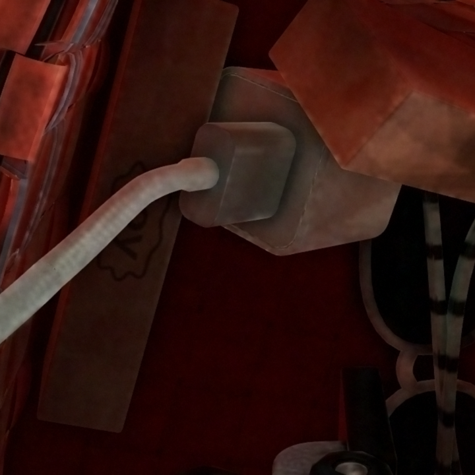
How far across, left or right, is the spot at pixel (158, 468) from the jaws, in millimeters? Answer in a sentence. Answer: The sideways correction needed to align the end effector with the spot at pixel (158, 468) is 58 mm left.
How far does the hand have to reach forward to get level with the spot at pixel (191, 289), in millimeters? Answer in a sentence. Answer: Moving straight along its axis, the tool tip reaches the level of the spot at pixel (191, 289) after 11 mm.
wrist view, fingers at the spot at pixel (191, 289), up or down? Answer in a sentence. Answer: Judging by the wrist camera, the tool tip reaches alignment with the spot at pixel (191, 289) by moving up.
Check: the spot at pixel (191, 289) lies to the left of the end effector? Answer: Yes
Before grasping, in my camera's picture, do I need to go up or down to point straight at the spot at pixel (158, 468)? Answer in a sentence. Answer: For the jaws to point directly at the spot at pixel (158, 468), the camera frame direction is down.
